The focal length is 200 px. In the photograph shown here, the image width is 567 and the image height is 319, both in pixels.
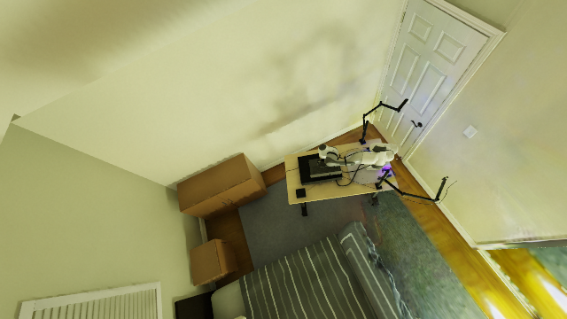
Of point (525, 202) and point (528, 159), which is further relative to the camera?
point (525, 202)

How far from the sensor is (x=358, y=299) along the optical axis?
85.94 inches

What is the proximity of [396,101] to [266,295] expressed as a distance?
2986 millimetres

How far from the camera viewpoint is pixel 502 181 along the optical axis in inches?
67.91

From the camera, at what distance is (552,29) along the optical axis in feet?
3.563

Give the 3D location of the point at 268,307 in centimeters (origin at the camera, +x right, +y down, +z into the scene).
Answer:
(-17.4, 176.6, 233.0)

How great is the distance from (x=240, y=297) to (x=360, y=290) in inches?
57.44

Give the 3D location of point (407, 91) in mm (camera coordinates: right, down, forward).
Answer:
(1482, -807, 2331)

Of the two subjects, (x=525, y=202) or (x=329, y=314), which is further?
(x=329, y=314)

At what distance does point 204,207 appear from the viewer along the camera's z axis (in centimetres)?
285.7

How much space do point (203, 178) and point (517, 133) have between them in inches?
128.11

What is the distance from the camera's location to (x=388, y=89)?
265.6 centimetres

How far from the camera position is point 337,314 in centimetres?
216.3

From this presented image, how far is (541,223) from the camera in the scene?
1582 millimetres

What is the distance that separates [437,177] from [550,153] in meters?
1.225

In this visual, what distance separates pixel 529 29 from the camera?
46.01 inches

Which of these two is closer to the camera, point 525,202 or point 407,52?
point 525,202
